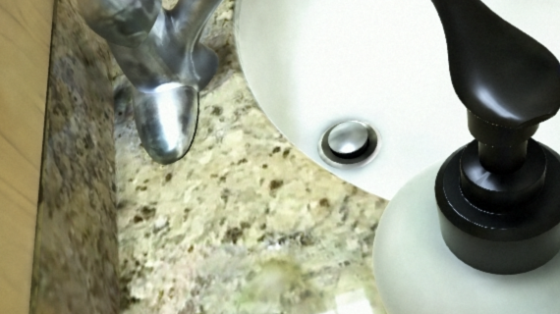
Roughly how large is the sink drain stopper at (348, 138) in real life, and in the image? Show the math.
Physical size ≈ 3.6 cm
Edges: (328, 138), (367, 138)
Size in the image = 367 − 328 = 39 px
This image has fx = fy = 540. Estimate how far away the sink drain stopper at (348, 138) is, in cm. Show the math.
Depth = focal length × physical size ÷ size in the image = 540 × 3.6 ÷ 39 = 49.8 cm
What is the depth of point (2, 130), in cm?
27.1
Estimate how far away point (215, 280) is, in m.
0.306
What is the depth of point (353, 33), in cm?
55.6
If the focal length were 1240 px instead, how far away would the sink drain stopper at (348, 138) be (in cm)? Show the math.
Depth = focal length × physical size ÷ size in the image = 1240 × 3.6 ÷ 39 = 114.5 cm
